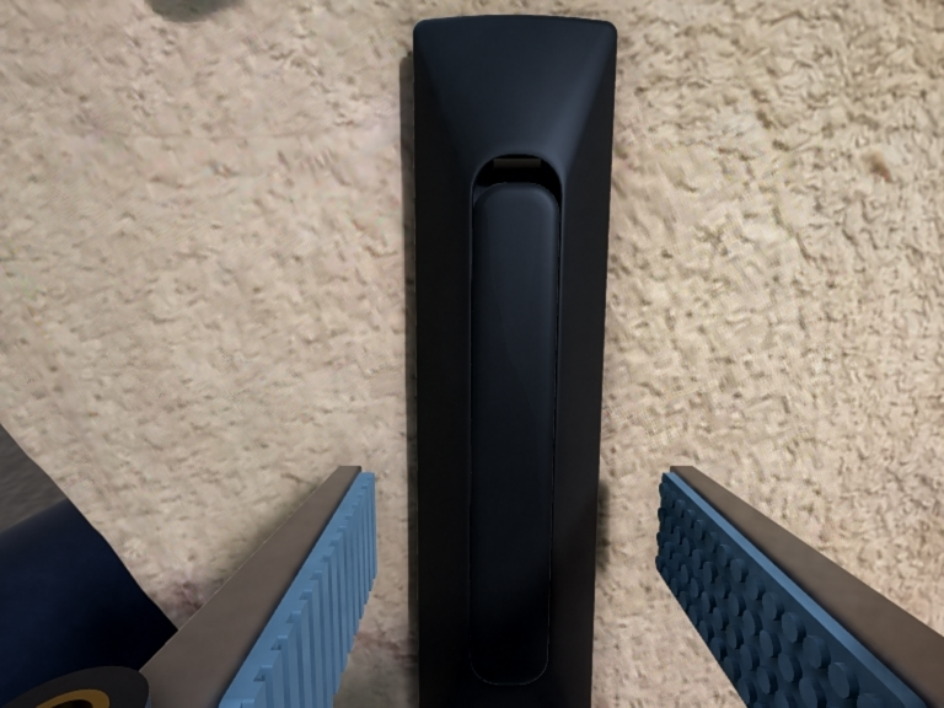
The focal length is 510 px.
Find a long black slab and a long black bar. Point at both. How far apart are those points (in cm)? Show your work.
Long black slab: pixel (570, 81), depth ≈ 10.5 cm
Long black bar: pixel (498, 457), depth ≈ 10.9 cm
Gap across the image ≈ 8.0 cm
Depth gap = 10.9 - 10.5 = 0.4 cm
Straight-line distance = √(gap across the image² + depth gap²) = √(8.0² + 0.4²) = 8.0 cm
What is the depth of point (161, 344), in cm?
12.4
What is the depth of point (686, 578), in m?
0.090
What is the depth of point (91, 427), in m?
0.127
